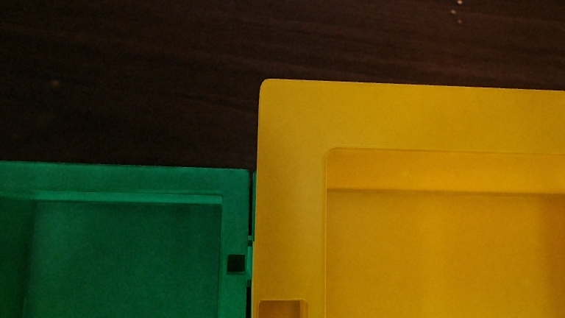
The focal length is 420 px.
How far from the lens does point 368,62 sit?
25.2 centimetres

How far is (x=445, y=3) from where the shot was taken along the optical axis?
26.4cm

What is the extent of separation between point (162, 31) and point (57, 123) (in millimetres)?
77

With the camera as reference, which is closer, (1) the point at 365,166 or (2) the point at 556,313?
(1) the point at 365,166

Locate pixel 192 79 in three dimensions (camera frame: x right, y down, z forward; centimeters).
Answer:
(-5.2, -4.5, 23.8)

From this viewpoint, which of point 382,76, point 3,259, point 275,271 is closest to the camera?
point 275,271

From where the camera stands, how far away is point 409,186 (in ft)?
0.401

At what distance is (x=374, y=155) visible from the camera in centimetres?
6.5

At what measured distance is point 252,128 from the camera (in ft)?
0.780

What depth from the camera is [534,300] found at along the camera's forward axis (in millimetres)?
135

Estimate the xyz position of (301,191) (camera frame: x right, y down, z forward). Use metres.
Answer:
(0.003, 0.005, 0.058)

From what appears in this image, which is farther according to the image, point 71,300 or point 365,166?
point 71,300

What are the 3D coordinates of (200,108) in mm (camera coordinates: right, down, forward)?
(-47, -29, 236)

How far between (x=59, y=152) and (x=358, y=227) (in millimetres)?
172

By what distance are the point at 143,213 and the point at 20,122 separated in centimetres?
8.3

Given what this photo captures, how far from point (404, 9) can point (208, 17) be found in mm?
122

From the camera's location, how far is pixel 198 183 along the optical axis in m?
0.151

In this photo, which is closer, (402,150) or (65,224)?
(402,150)

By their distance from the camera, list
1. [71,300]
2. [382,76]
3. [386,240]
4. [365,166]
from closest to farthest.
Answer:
[365,166]
[386,240]
[71,300]
[382,76]

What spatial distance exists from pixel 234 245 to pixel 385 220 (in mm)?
54

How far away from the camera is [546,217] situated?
0.140 metres

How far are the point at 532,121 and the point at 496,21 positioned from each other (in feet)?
0.795

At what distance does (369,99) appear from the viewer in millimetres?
60
